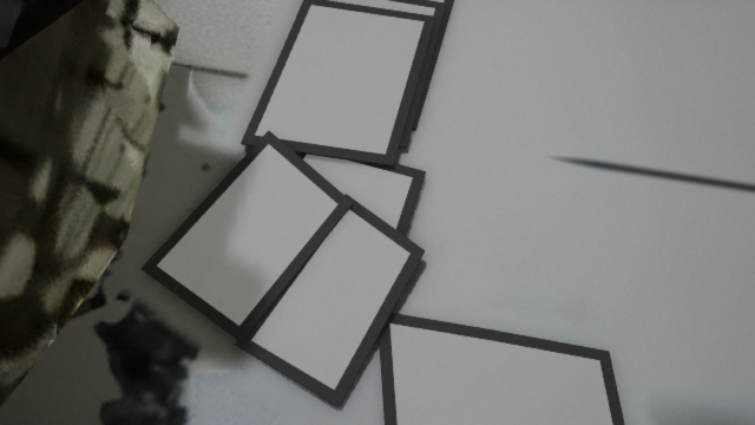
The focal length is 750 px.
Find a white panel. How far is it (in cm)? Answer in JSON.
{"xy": [342, 332], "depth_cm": 46.4}
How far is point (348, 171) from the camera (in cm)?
51.6
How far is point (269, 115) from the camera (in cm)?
53.0
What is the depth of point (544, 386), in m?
0.455
